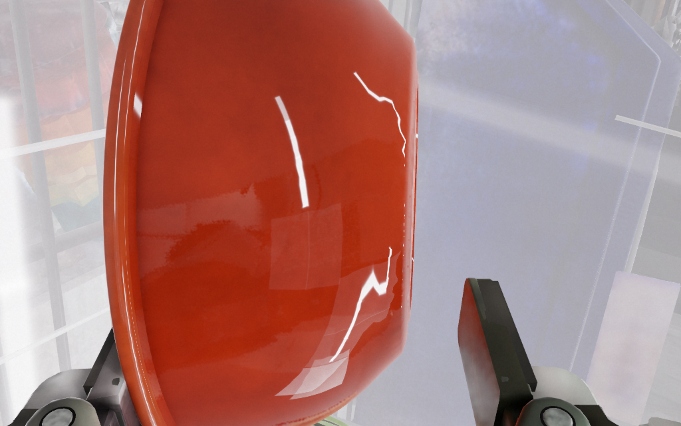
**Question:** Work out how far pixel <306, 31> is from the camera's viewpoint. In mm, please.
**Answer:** 119

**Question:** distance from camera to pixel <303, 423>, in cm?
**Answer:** 14.5

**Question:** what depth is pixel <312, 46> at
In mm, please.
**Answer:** 119

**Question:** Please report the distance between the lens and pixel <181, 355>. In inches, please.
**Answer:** 4.5

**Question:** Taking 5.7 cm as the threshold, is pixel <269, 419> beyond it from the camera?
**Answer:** yes

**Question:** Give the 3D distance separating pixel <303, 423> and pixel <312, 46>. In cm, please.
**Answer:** 9.1

